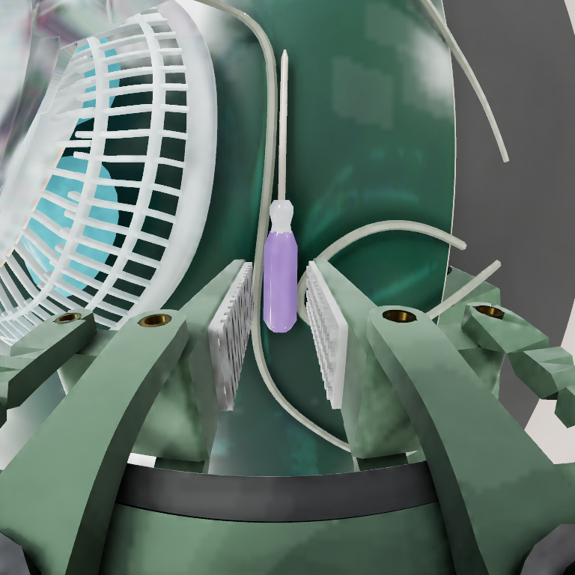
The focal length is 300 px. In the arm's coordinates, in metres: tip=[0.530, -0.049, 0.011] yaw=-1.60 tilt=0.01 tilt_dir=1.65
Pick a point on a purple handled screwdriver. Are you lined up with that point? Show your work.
Purple handled screwdriver: pixel (279, 278)
Where the gripper would land: (279, 281)
Error right in the picture ≈ 0.000 m
Error up in the picture ≈ 0.001 m
Picture right, in the arm's axes = (cos(yaw), sin(yaw)) = (cos(-1.60), sin(-1.60)) = (-0.029, -1.000)
Picture up, in the arm's axes = (-sin(yaw), cos(yaw)) = (1.000, -0.029)
Move = error right × picture right + error up × picture up = 0.000 × (-0.029, -1.000) + 0.001 × (1.000, -0.029) = (0.001, 0.000) m
Target = tip + move = (0.530, -0.049) + (0.001, 0.000) = (0.531, -0.049) m
Length of the move = √(0.001² + 0.000²) = 0.001 m
Lined up (within 0.02 m)? 0.001 < 0.02, so yes
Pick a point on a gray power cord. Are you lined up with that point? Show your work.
Gray power cord: pixel (270, 146)
Where the gripper would land: (279, 281)
Error right in the picture ≈ -0.003 m
Error up in the picture ≈ 0.061 m
Picture right, in the arm's axes = (cos(yaw), sin(yaw)) = (cos(-1.60), sin(-1.60)) = (-0.029, -1.000)
Picture up, in the arm's axes = (-sin(yaw), cos(yaw)) = (1.000, -0.029)
Move = error right × picture right + error up × picture up = -0.003 × (-0.029, -1.000) + 0.061 × (1.000, -0.029) = (0.061, 0.001) m
Target = tip + move = (0.530, -0.049) + (0.061, 0.001) = (0.591, -0.048) m
Length of the move = √(0.061² + 0.001²) = 0.061 m
Lined up (within 0.02 m)? 0.061 ≥ 0.02, so no
